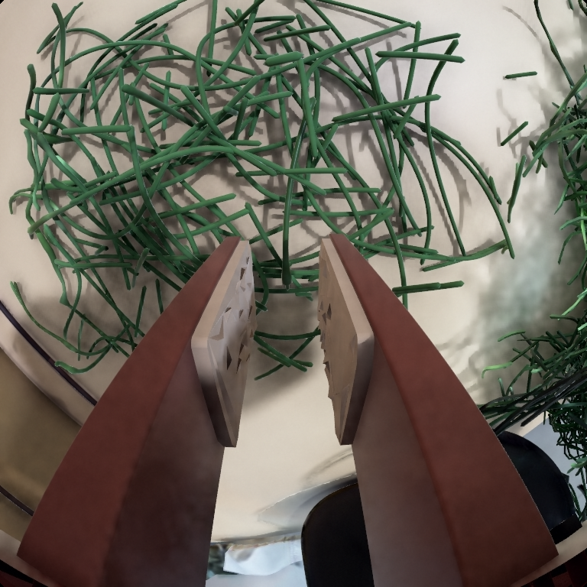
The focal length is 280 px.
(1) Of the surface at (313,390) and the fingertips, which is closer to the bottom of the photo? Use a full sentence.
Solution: The surface at (313,390) is nearer the bottom of the photo than the fingertips.
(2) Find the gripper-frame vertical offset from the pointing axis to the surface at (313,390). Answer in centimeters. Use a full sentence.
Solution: The TCP, moving up or down in the gripper frame to center on the surface at (313,390), needs to go 8.3 cm down.
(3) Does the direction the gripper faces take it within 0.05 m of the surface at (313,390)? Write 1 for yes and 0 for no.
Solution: 0
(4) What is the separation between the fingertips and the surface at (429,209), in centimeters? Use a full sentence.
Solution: The surface at (429,209) is located 5.9 cm from the end effector's fingertips.
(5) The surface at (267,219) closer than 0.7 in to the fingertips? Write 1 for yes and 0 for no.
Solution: 0
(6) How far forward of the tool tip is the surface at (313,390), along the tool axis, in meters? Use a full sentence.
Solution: Along the tool axis, the surface at (313,390) sits beyond the tool tip by 0.041 m.
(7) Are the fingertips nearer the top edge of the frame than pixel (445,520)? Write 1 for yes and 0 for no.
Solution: 1.
